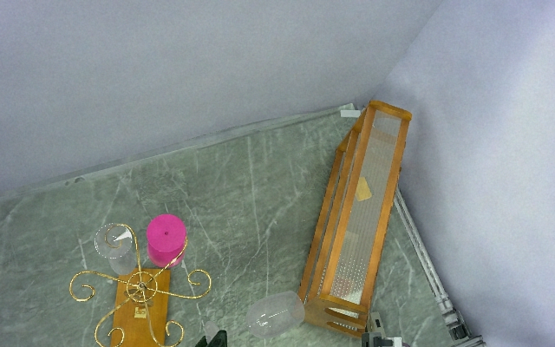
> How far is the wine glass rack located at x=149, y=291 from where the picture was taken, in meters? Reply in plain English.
1.43m.
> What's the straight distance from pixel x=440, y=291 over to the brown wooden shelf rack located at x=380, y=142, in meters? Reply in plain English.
Approximately 0.50m.
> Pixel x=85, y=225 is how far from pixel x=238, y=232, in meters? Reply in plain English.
Estimated: 0.38m.
